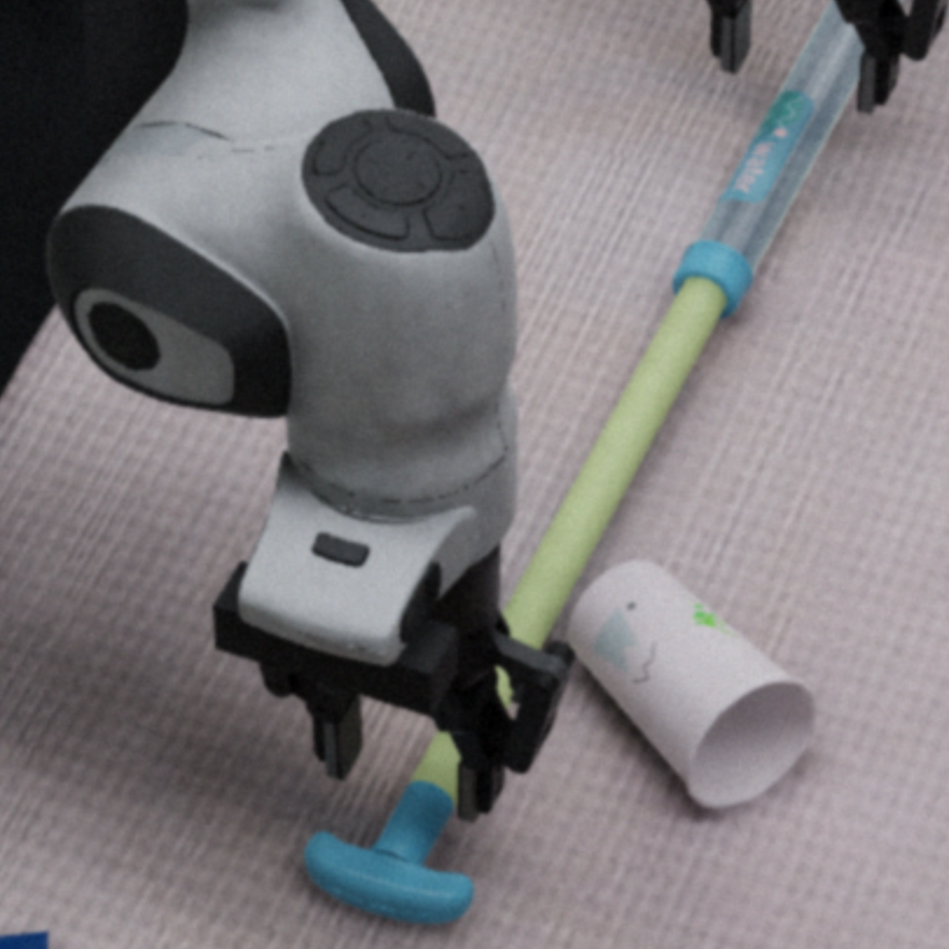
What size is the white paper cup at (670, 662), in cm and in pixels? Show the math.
Physical span ~ 11.5 cm
Edge pixels: (591, 583), (784, 775)
Span in the image = sqrt((784 - 591)**2 + (775 - 583)**2) = 272 px
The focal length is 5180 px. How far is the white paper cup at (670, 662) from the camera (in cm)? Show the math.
Distance from the camera = focal length * physical span / span in the image = 5180 * 11.5 / 272 = 219.0 cm
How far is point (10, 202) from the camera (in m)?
2.688
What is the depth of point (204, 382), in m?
1.921
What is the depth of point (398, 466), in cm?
193.5
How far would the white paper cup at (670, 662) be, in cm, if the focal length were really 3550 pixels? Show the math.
Distance from the camera = focal length * physical span / span in the image = 3550 * 11.5 / 272 = 150.1 cm
